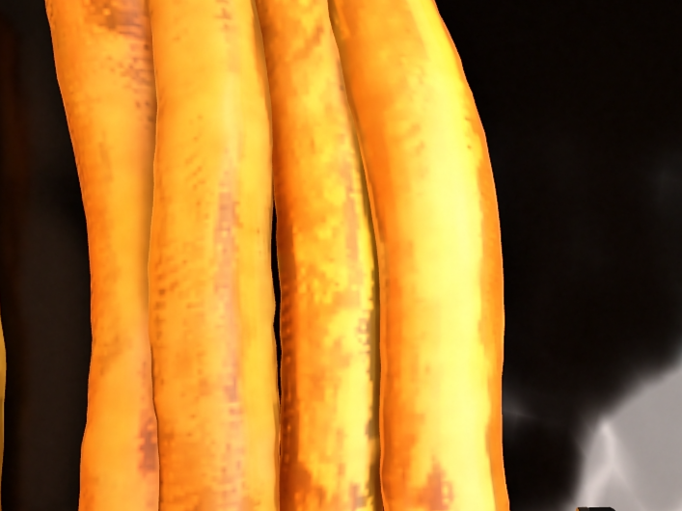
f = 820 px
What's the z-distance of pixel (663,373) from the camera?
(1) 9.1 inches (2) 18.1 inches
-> 1
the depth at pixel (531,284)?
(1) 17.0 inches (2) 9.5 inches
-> 2
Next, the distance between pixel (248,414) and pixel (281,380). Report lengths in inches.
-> 0.8 inches
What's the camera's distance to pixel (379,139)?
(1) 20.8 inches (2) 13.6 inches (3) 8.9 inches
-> 3
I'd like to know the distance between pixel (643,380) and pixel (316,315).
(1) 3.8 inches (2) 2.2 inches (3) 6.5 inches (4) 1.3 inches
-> 1
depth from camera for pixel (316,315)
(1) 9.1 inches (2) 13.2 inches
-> 1
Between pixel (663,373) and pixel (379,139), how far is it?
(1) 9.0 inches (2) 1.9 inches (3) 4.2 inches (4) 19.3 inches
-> 3
